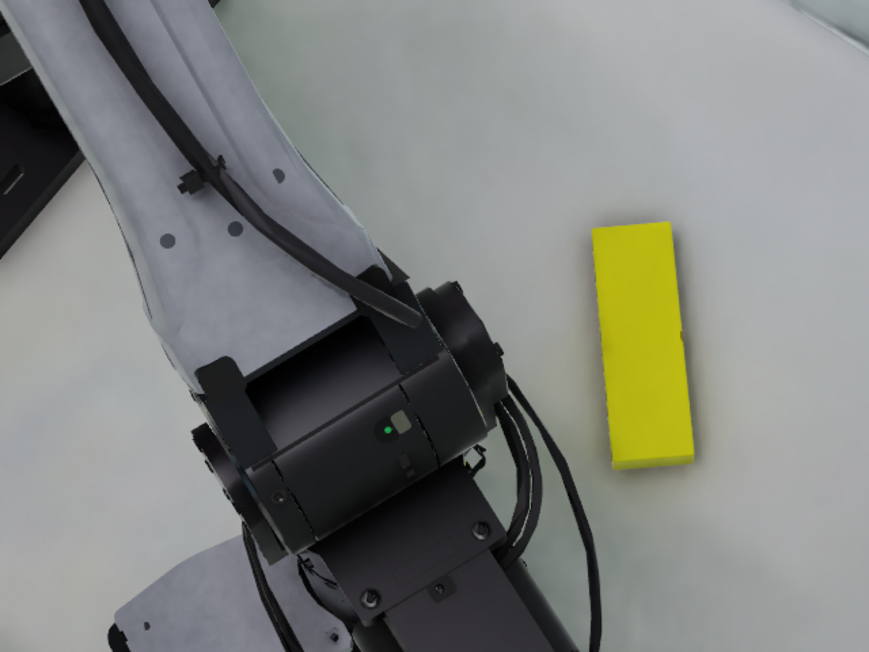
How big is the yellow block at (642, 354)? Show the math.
True size ≈ 9.8 cm
Edges: (631, 224), (653, 467)
Apparent size = √((653 - 631)² + (467 - 224)²) = 244 px
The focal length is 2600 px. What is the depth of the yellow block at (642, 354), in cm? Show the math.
Depth = focal length · true size / apparent size = 2600 · 9.8 / 244 = 104.4 cm
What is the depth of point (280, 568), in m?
0.879
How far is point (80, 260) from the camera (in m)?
1.043
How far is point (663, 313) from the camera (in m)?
1.004
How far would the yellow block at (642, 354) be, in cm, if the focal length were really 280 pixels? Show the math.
Depth = focal length · true size / apparent size = 280 · 9.8 / 244 = 11.2 cm
